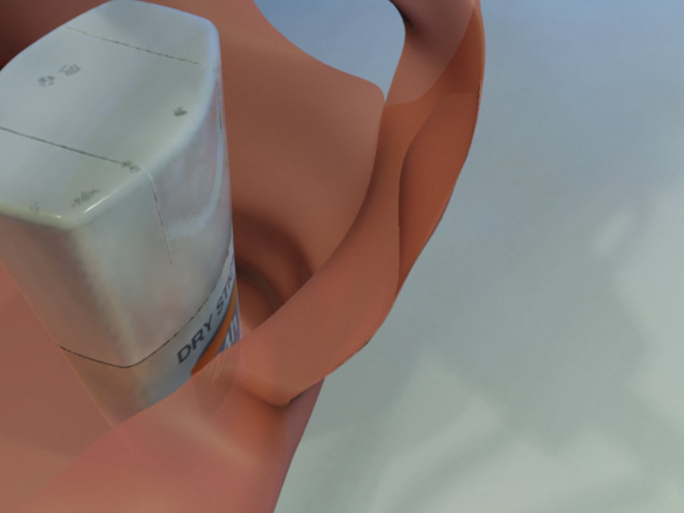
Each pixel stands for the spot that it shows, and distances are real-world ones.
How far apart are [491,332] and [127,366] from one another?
137mm

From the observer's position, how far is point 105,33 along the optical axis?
97 millimetres

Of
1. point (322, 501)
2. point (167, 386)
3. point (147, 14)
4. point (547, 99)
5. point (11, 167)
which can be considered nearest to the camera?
point (11, 167)

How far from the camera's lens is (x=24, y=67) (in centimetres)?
9.1

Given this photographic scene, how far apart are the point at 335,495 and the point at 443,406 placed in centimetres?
4.4

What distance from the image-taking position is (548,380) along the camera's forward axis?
20.9cm

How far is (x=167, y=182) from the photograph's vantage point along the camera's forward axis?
87mm

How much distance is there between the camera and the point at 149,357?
11.3cm

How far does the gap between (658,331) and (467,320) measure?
6.9cm

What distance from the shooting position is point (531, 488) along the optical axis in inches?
7.40

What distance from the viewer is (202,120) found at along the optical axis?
90 millimetres

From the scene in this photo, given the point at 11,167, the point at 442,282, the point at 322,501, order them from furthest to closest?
the point at 442,282 → the point at 322,501 → the point at 11,167

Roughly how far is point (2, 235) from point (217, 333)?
0.059m

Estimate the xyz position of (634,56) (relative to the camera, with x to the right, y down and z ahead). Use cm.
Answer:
(14.3, -9.8, 31.6)

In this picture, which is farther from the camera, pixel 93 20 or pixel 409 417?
pixel 409 417

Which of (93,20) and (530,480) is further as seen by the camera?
(530,480)

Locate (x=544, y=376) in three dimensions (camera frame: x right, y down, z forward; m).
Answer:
(0.066, 0.039, 0.209)

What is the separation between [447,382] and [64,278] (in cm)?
14.1

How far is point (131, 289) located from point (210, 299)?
0.028 m

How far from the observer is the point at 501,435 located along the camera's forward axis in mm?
196

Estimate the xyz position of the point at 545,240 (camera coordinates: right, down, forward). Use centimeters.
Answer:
(7.7, -0.6, 24.2)

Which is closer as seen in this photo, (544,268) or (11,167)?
(11,167)

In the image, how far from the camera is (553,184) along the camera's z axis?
0.259m
